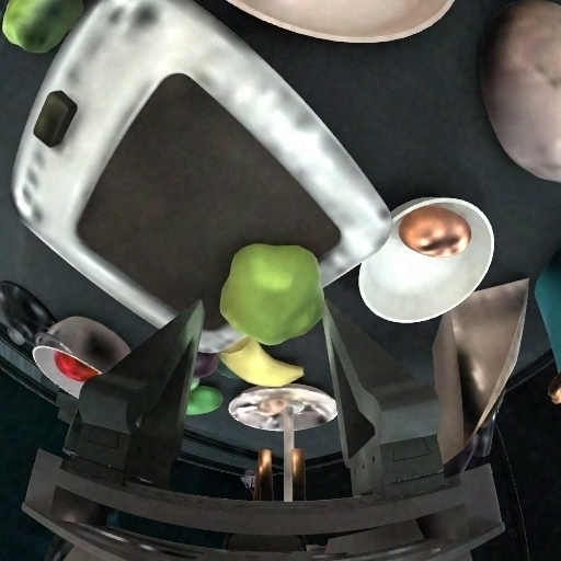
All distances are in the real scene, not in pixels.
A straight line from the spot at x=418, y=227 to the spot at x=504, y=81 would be 10.3 cm long.
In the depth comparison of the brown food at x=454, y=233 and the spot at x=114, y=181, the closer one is the spot at x=114, y=181.
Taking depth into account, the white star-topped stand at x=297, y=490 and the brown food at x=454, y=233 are 26.6 cm apart.
